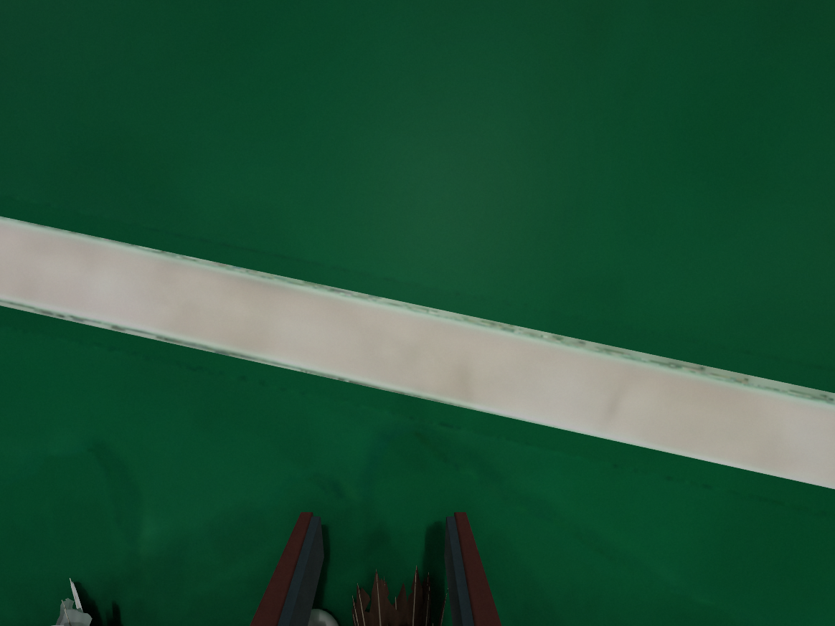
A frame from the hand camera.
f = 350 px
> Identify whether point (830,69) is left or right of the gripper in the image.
right
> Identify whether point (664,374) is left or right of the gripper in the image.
right
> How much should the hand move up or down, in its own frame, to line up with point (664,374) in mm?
up: 41 mm
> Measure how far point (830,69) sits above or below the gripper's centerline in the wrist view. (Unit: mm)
up: 185 mm
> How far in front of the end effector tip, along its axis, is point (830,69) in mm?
113 mm
